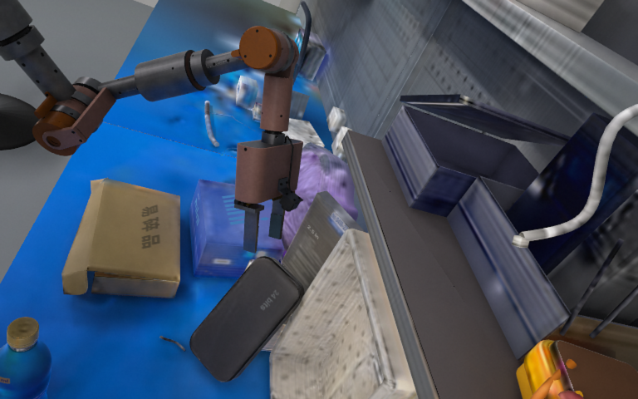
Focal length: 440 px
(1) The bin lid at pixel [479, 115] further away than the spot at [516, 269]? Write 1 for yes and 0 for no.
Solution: 1
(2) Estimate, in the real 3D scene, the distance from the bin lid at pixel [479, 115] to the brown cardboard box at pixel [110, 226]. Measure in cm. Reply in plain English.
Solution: Around 67.4 cm, point to point.
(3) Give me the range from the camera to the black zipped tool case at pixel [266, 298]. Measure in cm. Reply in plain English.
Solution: Roughly 73.2 cm.
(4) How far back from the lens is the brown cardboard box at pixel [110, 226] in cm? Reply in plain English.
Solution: Roughly 82.4 cm from the viewpoint.
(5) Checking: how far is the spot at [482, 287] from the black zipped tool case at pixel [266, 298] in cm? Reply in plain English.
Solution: Close to 38.7 cm.
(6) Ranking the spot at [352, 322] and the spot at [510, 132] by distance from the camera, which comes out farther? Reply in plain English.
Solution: The more distant is the spot at [352, 322].
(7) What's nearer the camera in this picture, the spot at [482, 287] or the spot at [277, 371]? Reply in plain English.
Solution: The spot at [482, 287] is nearer the lens.
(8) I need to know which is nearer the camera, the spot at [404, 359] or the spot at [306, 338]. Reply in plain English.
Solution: Closer: the spot at [404, 359]
